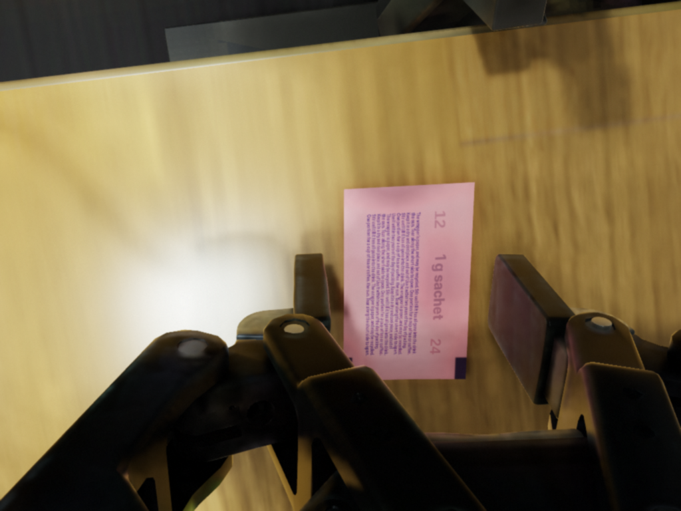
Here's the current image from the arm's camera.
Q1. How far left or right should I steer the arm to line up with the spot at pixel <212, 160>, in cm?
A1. 5.0 centimeters to the left.

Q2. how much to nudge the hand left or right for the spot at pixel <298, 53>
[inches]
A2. About 1.0 inches to the left, I think.

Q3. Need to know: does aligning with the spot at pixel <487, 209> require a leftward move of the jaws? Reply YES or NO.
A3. NO

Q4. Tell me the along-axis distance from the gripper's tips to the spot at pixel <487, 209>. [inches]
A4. Still 0.4 inches.

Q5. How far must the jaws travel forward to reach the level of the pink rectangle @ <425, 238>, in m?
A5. About 0.007 meters, forward only.

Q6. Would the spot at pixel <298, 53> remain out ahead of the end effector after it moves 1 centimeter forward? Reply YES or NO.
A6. YES

